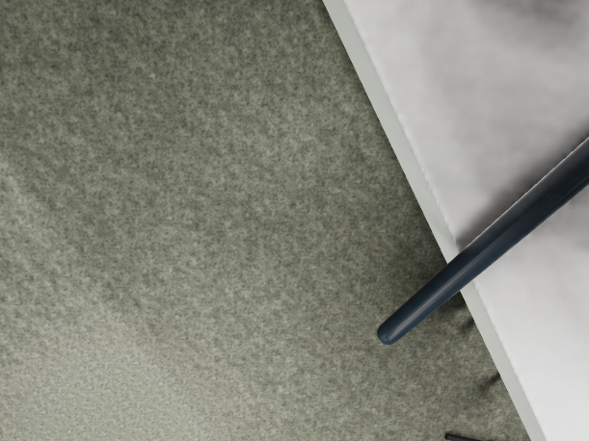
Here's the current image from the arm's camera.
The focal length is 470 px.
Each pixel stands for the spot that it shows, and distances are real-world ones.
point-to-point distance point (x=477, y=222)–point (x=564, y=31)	3.9 cm.
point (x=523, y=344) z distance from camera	10.7 cm.
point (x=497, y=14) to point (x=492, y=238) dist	4.1 cm.
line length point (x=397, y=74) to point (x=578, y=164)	3.8 cm.
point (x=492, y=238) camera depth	9.2 cm.
